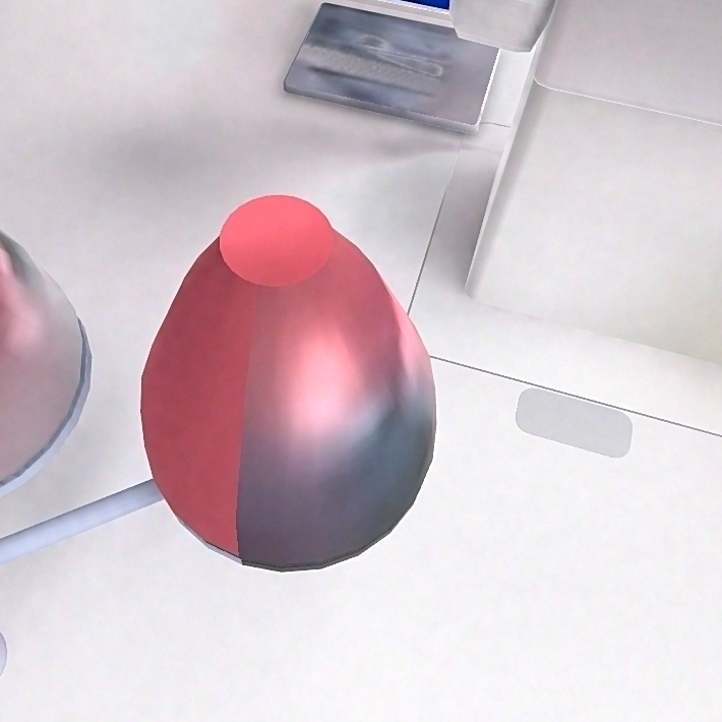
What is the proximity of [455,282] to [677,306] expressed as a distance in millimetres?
110

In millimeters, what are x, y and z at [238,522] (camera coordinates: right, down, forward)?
(-32, 42, 184)

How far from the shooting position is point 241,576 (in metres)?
0.31

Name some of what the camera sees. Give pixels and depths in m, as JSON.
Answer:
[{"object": "red grey cone", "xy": [325, 419], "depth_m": 0.163}, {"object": "flat grey slab", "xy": [449, 68], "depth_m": 0.469}]

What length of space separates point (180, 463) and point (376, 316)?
6.4 centimetres

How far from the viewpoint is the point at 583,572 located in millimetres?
325

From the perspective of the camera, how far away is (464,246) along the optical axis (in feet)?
1.34

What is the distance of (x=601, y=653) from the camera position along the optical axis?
30.9cm

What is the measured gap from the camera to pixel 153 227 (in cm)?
40.5

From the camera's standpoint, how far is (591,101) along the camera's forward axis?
0.27 m

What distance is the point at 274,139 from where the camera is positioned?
44.2cm

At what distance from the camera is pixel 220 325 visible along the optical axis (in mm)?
150

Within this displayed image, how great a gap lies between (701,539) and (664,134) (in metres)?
0.18

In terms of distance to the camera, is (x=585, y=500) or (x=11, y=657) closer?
(x=11, y=657)

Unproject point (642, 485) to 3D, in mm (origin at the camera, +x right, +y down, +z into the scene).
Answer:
(132, 59, 347)

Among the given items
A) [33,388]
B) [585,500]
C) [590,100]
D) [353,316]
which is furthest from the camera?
[585,500]

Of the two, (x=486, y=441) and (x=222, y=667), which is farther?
(x=486, y=441)

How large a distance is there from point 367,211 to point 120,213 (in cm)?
14.3
